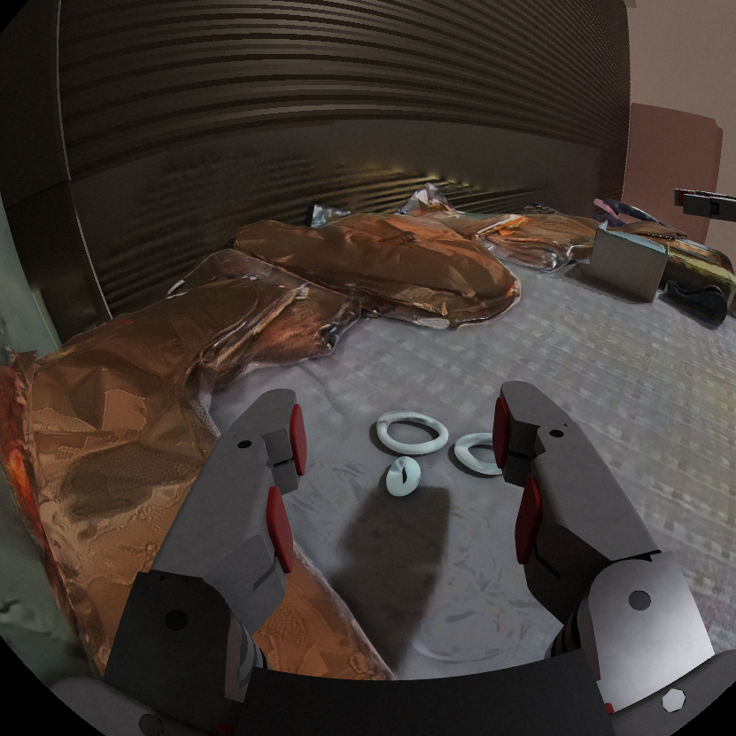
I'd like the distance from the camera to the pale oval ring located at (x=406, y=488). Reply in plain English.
Close to 19.9 centimeters.
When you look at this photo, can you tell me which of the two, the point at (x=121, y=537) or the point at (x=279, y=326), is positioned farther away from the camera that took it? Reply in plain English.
The point at (x=279, y=326), by depth.
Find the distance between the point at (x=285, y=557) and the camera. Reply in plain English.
Roughly 9.7 centimeters from the viewpoint.
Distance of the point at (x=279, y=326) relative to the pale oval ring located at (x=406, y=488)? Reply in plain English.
approx 20.0 centimeters
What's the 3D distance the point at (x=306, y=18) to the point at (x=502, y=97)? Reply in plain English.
Just about 67.5 centimeters.
